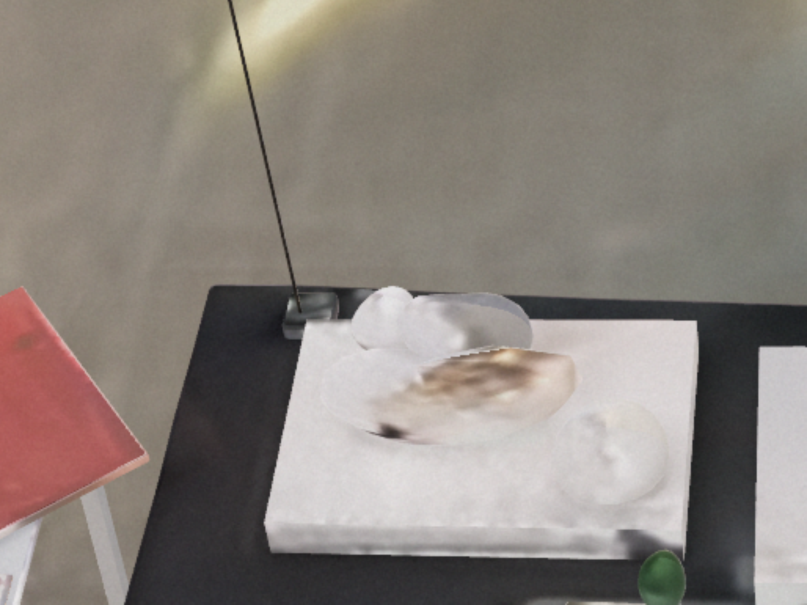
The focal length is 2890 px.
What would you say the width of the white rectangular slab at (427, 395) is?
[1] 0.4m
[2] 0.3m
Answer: 2
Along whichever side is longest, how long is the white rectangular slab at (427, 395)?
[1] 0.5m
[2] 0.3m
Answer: 1
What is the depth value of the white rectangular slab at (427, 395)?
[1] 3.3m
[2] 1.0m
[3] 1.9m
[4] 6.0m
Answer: 1
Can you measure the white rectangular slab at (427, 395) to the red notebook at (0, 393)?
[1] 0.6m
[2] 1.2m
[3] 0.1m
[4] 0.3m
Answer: 1
